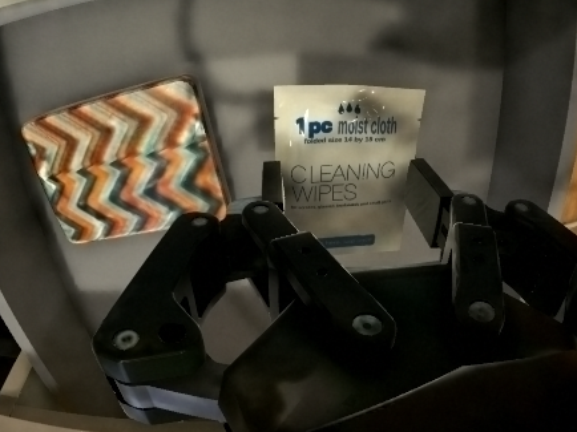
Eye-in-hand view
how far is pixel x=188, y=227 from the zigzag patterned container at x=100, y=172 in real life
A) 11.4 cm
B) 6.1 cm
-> A
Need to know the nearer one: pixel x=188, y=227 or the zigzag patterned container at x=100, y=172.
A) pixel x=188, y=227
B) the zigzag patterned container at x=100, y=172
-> A
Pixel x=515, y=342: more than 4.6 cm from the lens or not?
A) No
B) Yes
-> B
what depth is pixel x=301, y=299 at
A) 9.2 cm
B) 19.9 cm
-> A
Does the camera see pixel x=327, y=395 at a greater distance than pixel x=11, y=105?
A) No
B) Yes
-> A
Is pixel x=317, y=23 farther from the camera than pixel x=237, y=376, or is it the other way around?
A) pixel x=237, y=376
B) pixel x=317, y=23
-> B
